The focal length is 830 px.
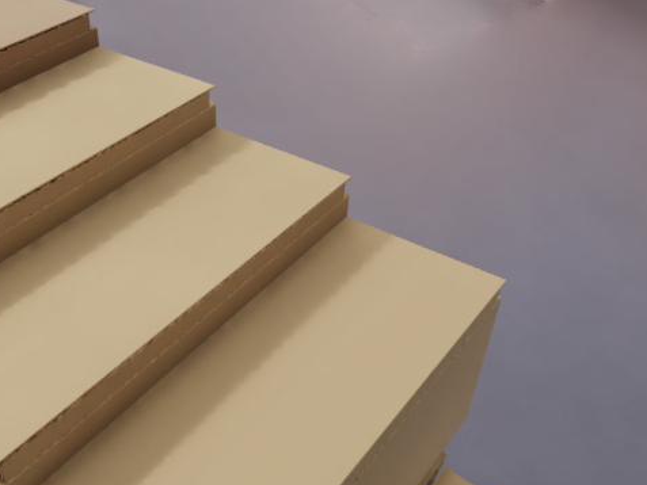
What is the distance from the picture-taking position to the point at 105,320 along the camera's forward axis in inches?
12.95

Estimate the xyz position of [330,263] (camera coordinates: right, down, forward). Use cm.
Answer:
(0.3, 1.0, 39.8)

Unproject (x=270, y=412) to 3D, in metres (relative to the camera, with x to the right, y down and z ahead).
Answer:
(-0.021, 0.066, 0.325)

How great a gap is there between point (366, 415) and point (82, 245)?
14.8 centimetres

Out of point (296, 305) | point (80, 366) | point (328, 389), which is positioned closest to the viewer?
point (80, 366)

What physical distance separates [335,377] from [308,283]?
0.060 m

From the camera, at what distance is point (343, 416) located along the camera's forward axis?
32.3cm

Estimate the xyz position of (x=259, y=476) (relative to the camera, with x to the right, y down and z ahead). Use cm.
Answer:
(-2.3, 8.4, 30.1)

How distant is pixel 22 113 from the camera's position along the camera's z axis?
413 millimetres

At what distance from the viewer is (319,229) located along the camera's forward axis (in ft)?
1.333

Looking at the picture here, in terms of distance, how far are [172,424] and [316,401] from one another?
56mm

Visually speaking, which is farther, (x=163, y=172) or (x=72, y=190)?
(x=163, y=172)

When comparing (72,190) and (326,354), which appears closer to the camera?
(326,354)

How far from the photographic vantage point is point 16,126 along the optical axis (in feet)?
1.319

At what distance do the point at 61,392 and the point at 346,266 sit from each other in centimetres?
15.0

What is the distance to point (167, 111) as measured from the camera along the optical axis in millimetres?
412

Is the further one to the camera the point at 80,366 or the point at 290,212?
the point at 290,212

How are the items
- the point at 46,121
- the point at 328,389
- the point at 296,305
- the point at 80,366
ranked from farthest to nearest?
the point at 46,121 > the point at 296,305 > the point at 328,389 > the point at 80,366

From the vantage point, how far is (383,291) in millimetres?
381

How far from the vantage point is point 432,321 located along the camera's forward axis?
36.5cm

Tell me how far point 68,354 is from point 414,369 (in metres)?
0.137

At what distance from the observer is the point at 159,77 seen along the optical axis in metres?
0.443

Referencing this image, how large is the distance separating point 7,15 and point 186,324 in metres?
0.231
